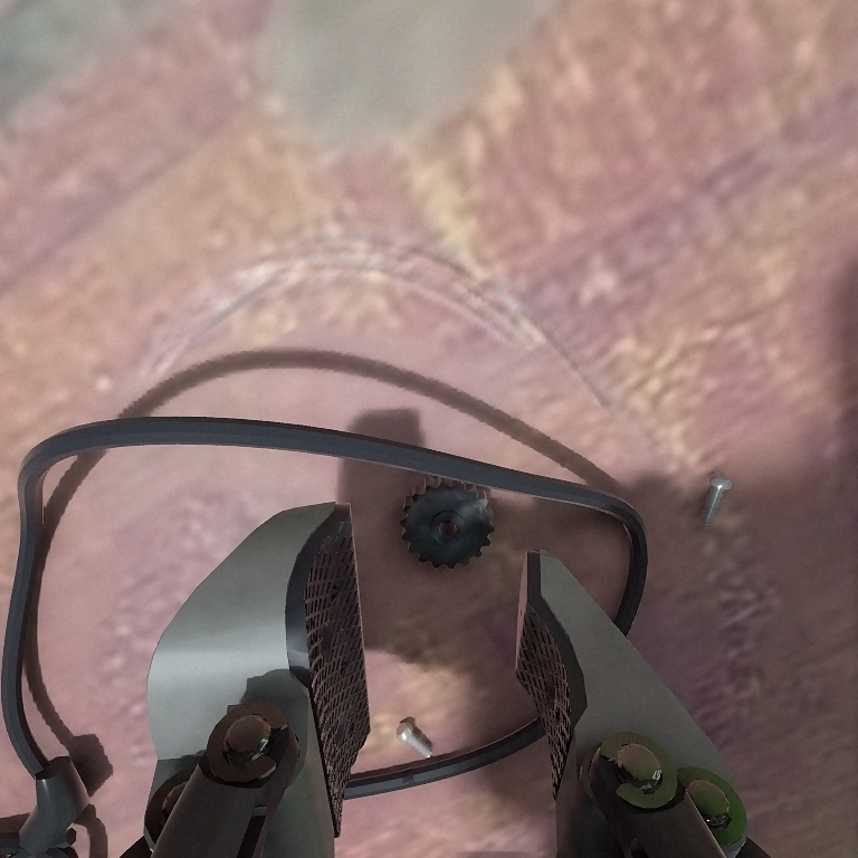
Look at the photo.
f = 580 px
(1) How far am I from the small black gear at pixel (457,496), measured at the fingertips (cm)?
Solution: Around 1.5 cm to the small black gear at pixel (457,496).
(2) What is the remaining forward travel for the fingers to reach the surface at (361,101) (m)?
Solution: Roughly 0.041 m.
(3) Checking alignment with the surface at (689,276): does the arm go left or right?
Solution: Looks like right.
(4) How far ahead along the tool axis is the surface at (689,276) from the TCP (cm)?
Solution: Around 3.2 cm forward.
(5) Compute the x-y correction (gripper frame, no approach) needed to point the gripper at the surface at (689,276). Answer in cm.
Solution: The in-plane displacement from the gripper axis to the surface at (689,276) amounts to 5.3 cm right and 5.1 cm up.
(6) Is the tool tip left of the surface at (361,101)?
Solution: no
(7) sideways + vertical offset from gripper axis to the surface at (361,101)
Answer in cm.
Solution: The sideways and vertical offset from the gripper's axis to the surface at (361,101) is 1.6 cm left and 8.3 cm up.
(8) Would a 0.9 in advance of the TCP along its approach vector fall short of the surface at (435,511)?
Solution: no
